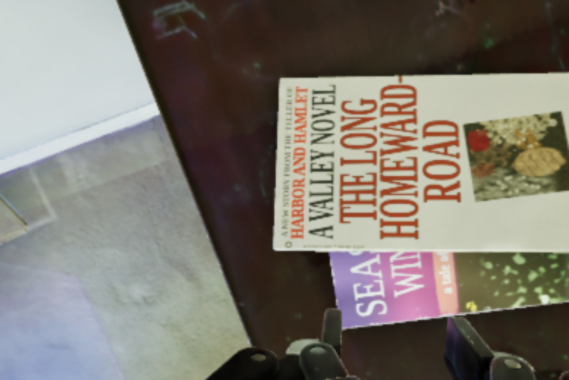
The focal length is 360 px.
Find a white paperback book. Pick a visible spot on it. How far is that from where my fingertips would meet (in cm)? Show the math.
Where the fingertips would meet: pixel (392, 336), depth ≈ 16.4 cm
White paperback book: pixel (525, 176), depth ≈ 20.3 cm
Forward = object depth − fingertip depth = 20.3 − 16.4 = 3.9 cm
Right of the fingertips ≈ 8.3 cm
Down from the fingertips ≈ -7.8 cm
Total distance = √(forward² + right² + down²) = √(3.9² + 8.3² + (-7.8)²) = 12.0 cm
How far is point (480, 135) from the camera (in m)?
0.21
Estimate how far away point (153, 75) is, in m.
0.25
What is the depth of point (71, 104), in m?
0.78
